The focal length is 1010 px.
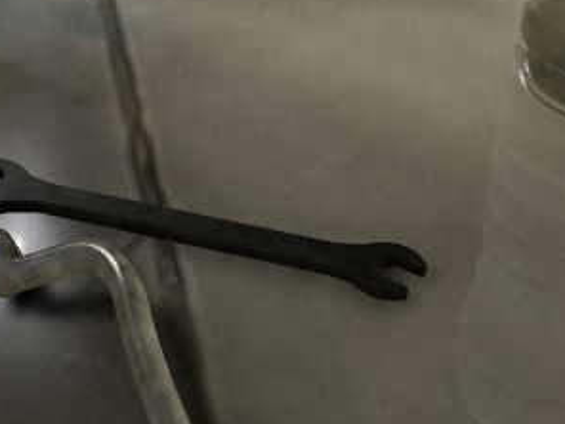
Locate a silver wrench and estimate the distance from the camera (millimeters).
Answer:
(65,258), 213 millimeters

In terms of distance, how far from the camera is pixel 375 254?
0.23 m

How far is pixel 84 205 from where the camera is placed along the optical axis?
247mm

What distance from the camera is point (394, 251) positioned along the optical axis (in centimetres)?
23.5

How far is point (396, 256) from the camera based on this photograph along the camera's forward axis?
0.768 ft

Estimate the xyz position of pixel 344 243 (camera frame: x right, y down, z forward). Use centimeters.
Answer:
(1.4, 0.7, 23.7)

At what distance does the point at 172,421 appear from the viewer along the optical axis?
0.18m

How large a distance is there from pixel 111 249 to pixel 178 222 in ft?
0.11

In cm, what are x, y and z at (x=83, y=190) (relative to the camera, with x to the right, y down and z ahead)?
(-5.0, -0.5, 25.2)

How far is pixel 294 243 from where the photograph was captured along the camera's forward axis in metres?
0.24

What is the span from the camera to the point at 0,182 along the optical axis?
253 mm

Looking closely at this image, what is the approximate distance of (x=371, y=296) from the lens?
22.8cm
